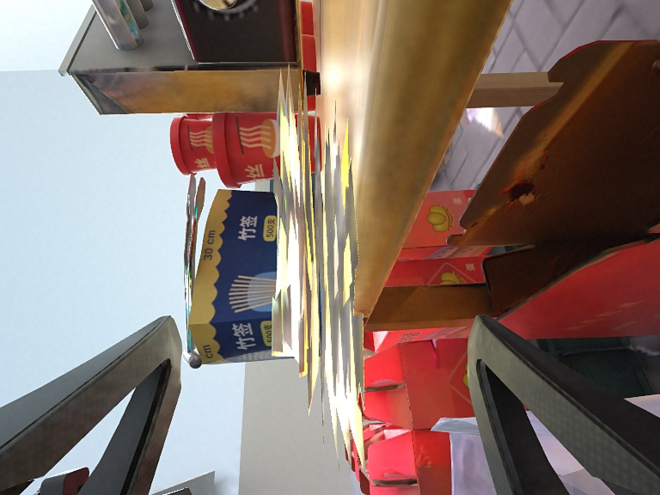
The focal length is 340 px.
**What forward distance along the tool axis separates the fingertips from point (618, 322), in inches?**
The along-axis distance from the fingertips to point (618, 322) works out to 7.8 inches.

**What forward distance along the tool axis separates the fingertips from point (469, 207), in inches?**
The along-axis distance from the fingertips to point (469, 207) works out to 11.6 inches.

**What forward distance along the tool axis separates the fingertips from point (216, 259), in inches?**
The along-axis distance from the fingertips to point (216, 259) works out to 9.9 inches.

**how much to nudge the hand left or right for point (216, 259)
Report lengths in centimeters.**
The lateral shift required before the jaws line up with point (216, 259) is 12.6 centimeters left.

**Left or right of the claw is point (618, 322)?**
Compared with the jaws, point (618, 322) is off to the right.

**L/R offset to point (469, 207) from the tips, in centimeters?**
I need to move sideways to line up with point (469, 207), and the move is 16.9 centimeters right.

